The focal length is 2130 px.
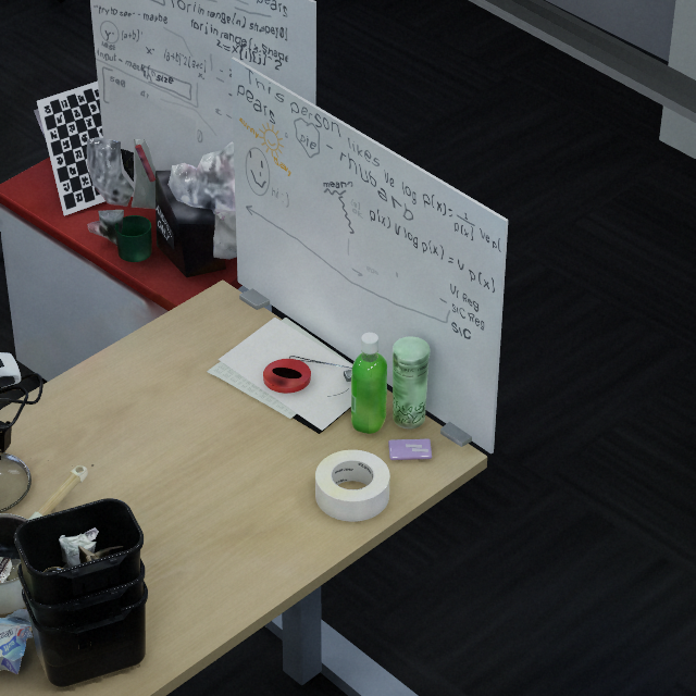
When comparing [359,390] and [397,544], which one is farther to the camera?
[397,544]

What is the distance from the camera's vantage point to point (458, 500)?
497.1 centimetres

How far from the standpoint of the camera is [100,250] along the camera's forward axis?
474.7cm

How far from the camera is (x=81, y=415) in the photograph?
4.033 meters

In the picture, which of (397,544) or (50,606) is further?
(397,544)

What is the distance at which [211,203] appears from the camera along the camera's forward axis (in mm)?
4586

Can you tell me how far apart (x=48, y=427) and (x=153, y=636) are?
1.875 feet

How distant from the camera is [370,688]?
448.8 centimetres

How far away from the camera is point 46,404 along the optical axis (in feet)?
13.314

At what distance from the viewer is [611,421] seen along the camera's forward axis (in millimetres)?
5182

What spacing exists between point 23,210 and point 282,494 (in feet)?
4.313

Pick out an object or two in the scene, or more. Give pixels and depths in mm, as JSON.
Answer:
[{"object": "paper sheet", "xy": [246, 364], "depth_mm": 4137}, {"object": "white tape roll", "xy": [337, 472], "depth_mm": 3870}, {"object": "red tape roll", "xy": [293, 382], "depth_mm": 4077}]

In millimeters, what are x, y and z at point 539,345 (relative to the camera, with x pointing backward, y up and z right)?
(-5399, 7, 486)

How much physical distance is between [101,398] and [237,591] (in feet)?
1.876

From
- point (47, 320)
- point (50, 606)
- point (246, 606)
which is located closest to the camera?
point (50, 606)

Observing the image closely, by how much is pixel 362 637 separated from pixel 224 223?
37.47 inches

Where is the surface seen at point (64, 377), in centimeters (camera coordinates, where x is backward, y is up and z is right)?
(-411.6, -5.8, -54.7)

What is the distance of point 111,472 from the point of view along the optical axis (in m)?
3.916
